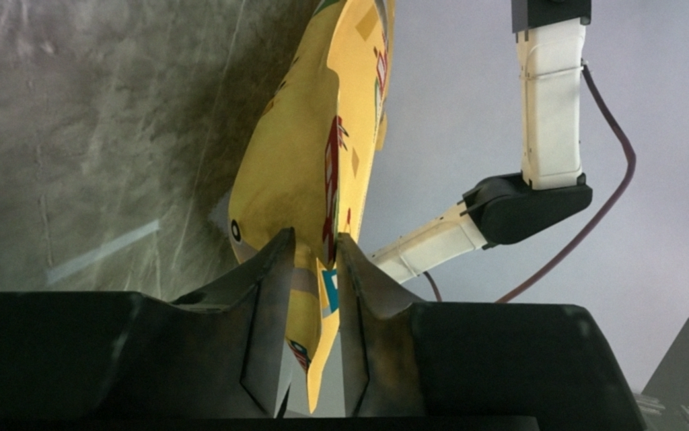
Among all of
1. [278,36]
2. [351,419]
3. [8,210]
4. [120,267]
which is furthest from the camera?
[278,36]

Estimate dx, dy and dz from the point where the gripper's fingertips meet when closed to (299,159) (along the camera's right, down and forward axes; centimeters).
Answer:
(-1.3, -3.7, 5.4)

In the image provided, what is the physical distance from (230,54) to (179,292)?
8.17 inches

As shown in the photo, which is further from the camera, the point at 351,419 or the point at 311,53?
the point at 311,53

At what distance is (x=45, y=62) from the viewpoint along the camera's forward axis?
149 millimetres

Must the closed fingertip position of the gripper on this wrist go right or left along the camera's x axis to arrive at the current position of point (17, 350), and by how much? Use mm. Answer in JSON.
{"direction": "left", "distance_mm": 17}

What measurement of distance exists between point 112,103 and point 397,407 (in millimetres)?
212

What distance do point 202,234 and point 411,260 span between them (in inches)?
11.68

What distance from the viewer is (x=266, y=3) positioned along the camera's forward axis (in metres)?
0.34

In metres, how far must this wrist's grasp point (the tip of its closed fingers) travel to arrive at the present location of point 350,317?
0.05

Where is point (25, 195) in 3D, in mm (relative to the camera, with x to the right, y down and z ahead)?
(-140, -9, 154)

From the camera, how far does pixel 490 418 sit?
0.098 ft

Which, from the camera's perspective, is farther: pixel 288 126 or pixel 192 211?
pixel 192 211

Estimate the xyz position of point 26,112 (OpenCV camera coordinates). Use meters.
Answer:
(-0.133, -0.043, 0.147)

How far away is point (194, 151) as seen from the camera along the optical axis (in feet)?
0.91

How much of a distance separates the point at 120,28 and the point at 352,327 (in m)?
0.20

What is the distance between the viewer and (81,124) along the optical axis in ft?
0.57

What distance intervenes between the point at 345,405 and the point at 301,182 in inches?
4.30

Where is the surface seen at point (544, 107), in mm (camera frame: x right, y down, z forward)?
(225, -122, 393)

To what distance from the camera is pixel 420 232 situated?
500mm

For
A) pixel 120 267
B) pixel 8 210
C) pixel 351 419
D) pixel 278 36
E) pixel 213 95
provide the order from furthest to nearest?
1. pixel 278 36
2. pixel 213 95
3. pixel 120 267
4. pixel 8 210
5. pixel 351 419

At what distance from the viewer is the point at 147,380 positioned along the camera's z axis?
0.04m

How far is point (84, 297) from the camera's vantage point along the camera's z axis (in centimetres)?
3.5

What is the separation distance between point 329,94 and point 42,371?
203 mm

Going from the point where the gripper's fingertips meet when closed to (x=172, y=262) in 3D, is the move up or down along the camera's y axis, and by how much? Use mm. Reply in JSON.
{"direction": "down", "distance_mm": 33}

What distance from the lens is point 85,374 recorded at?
0.03 m
